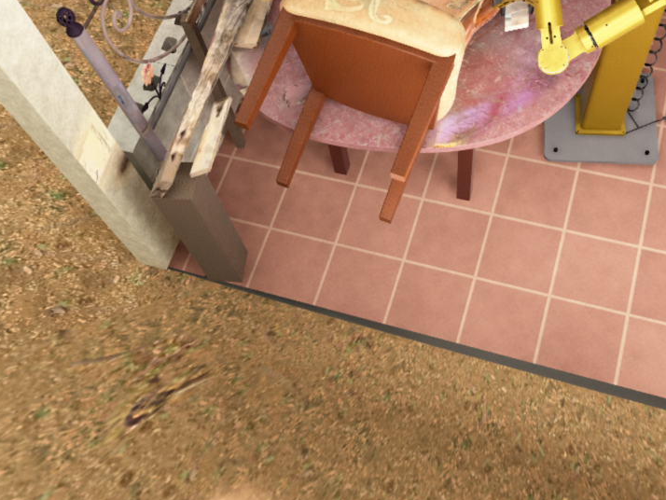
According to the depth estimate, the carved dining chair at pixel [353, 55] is 2.0 meters from the camera.
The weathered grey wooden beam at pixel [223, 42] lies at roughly 2.5 meters from the camera.
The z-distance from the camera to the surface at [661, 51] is 3.2 meters.
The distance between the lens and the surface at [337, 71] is 2.1 meters.
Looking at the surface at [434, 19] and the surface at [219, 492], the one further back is the surface at [219, 492].
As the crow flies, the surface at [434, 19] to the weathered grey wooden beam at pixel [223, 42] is 0.9 meters.
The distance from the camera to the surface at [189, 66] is 2.9 meters.
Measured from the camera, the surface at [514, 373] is 2.9 meters away.
